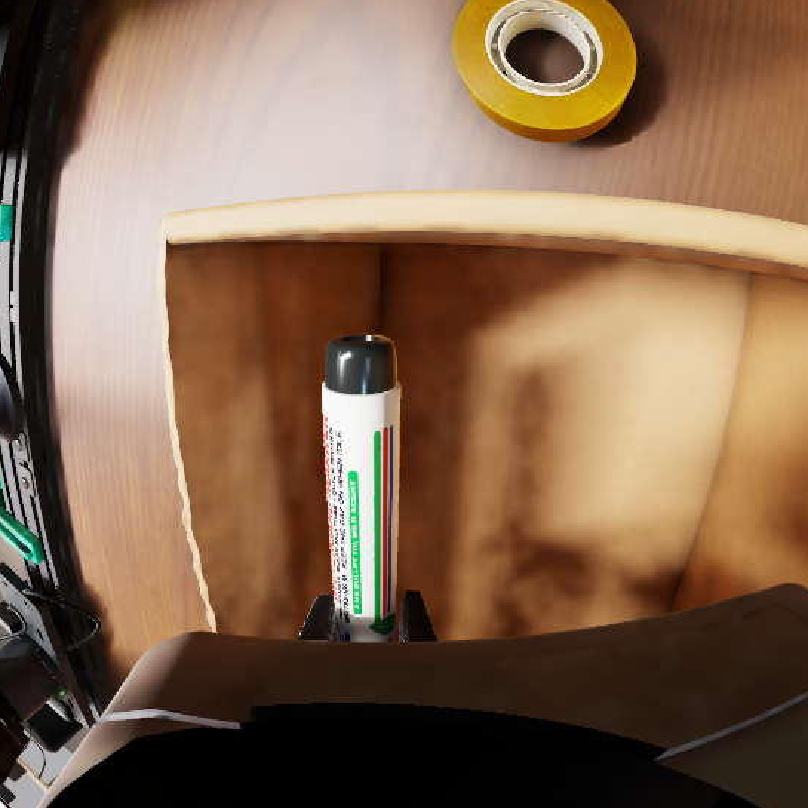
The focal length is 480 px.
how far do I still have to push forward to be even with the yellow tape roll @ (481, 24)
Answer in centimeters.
8.0 cm

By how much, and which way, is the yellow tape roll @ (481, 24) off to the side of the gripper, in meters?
right by 0.034 m

